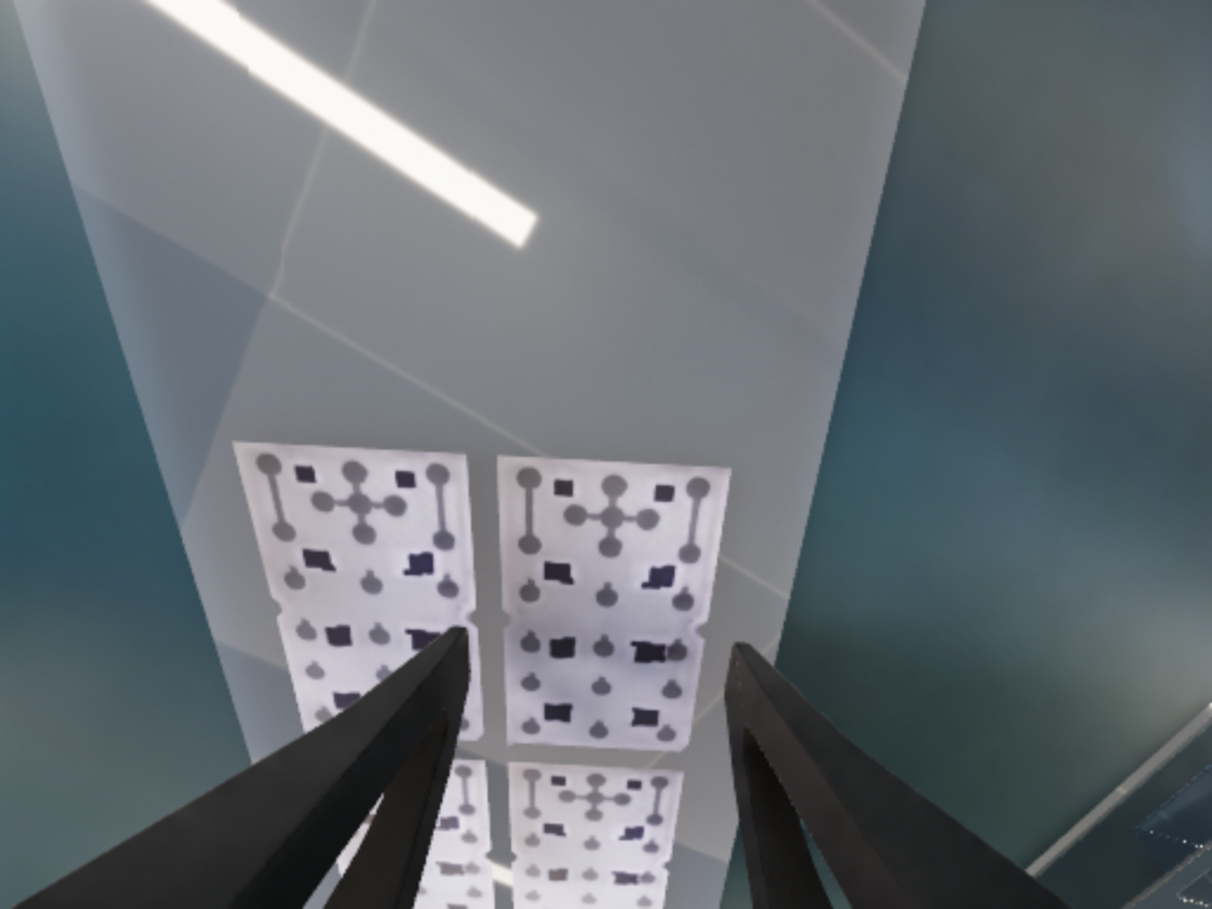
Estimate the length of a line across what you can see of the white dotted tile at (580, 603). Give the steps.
Actual span ≈ 4.4 cm
Opposite edges: (502, 599), (707, 611)
Span in pixels = √((707 − 502)² + (611 − 599)²) = 205 px
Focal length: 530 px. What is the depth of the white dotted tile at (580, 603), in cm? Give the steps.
Distance from the camera = focal length × actual span / span in pixels = 530 × 4.4 / 205 = 11.4 cm
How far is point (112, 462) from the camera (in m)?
0.108
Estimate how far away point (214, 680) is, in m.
0.131
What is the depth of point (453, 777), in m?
0.136
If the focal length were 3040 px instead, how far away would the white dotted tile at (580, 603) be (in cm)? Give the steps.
Distance from the camera = focal length × actual span / span in pixels = 3040 × 4.4 / 205 = 65.2 cm
